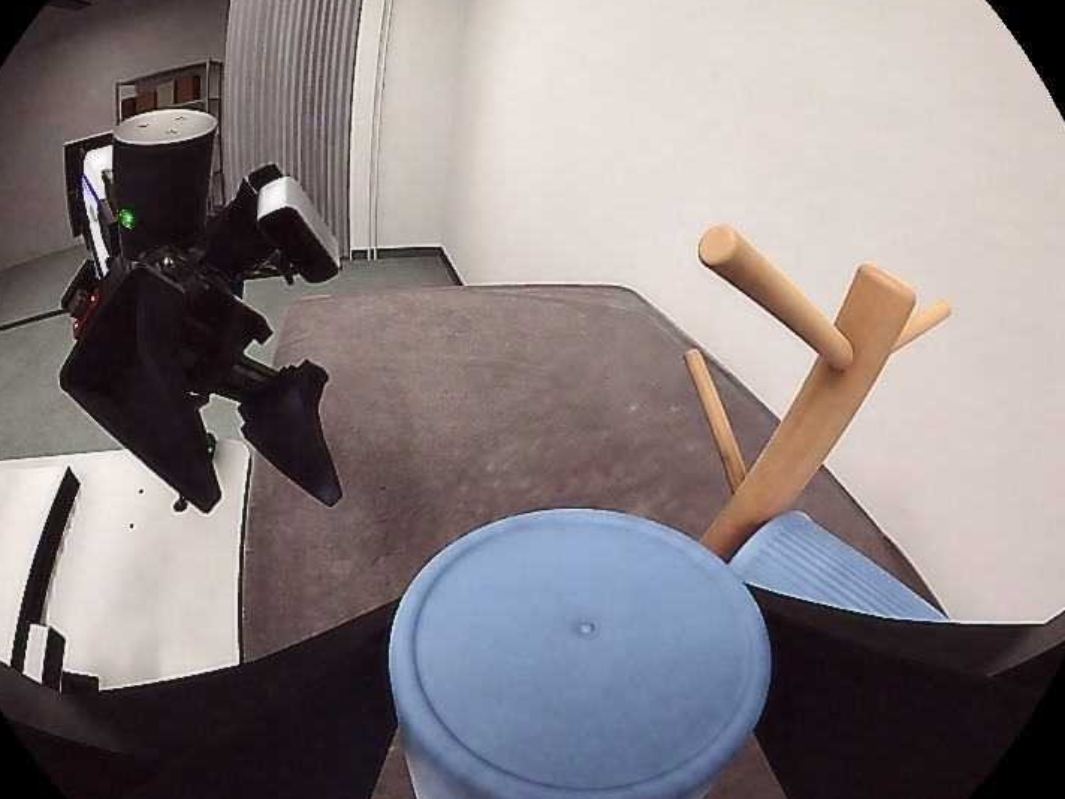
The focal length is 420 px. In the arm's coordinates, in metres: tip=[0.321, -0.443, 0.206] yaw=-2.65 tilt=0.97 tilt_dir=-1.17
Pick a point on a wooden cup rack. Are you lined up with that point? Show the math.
Wooden cup rack: pixel (872, 328)
Spot straight below the gripper: (481, 743)
Offset right in the image ≈ 0.098 m
Offset up in the image ≈ 0.062 m
Image right, in the arm's axes = (cos(yaw), sin(yaw)) = (cos(-2.65), sin(-2.65)) = (-0.882, -0.472)
Image up, in the arm's axes = (-sin(yaw), cos(yaw)) = (0.472, -0.882)
Move = offset right × image right + offset up × image up = 0.098 × (-0.882, -0.472) + 0.062 × (0.472, -0.882) = (-0.057, -0.101) m
Goal = tip + move = (0.321, -0.443) + (-0.057, -0.101) = (0.264, -0.544) m
Distance to move = √((-0.057)² + (-0.101)²) = 0.116 m
Lined up (within 0.02 m)? 0.116 ≥ 0.02, so no
